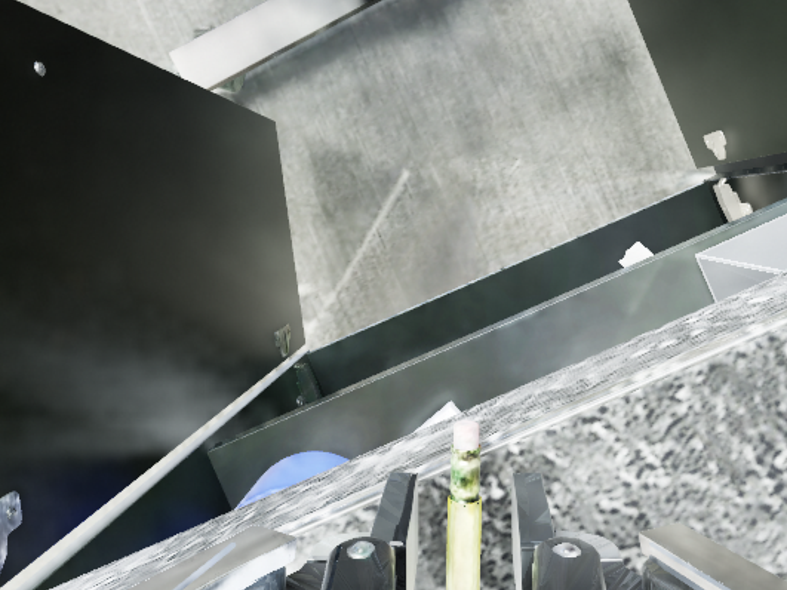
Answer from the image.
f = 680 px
Taken left-right from the claw, the surface at [8, 70] is located 25.8 centimeters to the left.
The sideways and vertical offset from the gripper's axis to the surface at [9, 562] is 22.5 centimeters to the left and 9.9 centimeters down.
Moving straight along its axis, the tool tip reaches the level of the surface at [8, 70] after 21.8 centimeters.
The approach depth from the fingertips to the surface at [9, 562] is about 16.6 centimeters.
In the gripper's own frame, the surface at [8, 70]'s up/down displacement from the approach line is 15.2 centimeters up.
